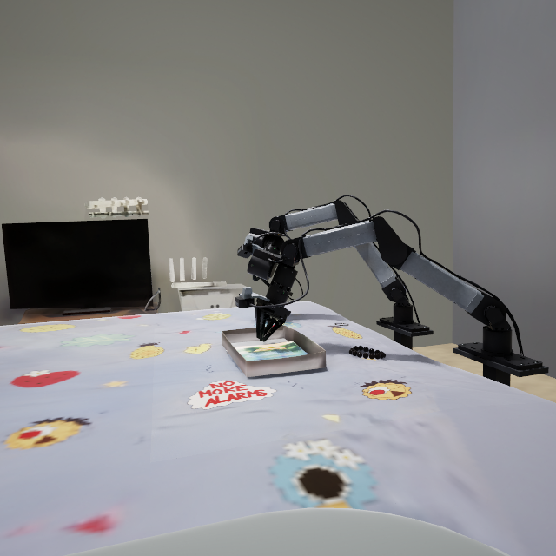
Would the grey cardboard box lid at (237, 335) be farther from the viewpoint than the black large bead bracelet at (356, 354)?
yes
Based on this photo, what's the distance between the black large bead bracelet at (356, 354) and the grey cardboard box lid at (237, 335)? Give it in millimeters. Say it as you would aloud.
three hundred forty-four millimetres
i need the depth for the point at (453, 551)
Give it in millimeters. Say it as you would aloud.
one hundred eighty millimetres
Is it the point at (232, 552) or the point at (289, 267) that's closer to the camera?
the point at (232, 552)
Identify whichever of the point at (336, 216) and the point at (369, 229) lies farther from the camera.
the point at (336, 216)
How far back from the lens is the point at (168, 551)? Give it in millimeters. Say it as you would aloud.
one hundred eighty-two millimetres
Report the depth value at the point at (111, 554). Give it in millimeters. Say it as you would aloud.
one hundred eighty-seven millimetres
